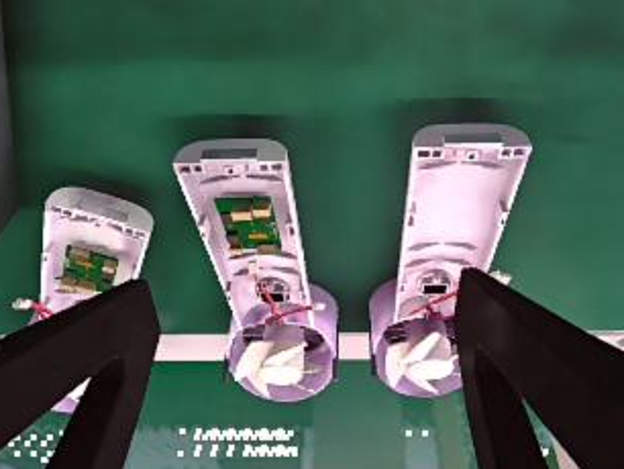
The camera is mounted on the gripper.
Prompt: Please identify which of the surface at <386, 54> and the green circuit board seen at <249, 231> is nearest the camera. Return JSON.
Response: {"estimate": "surface at <386, 54>"}

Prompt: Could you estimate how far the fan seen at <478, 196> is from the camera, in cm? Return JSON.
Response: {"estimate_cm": 18.8}

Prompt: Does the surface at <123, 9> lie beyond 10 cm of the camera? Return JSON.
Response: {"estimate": true}

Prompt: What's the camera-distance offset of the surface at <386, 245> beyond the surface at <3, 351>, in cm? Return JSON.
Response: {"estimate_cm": 18.2}

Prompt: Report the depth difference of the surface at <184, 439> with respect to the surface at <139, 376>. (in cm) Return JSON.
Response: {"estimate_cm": 41.8}

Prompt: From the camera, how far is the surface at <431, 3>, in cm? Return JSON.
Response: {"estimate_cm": 14.7}

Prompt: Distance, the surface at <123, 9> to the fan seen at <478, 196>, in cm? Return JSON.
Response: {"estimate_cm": 14.8}

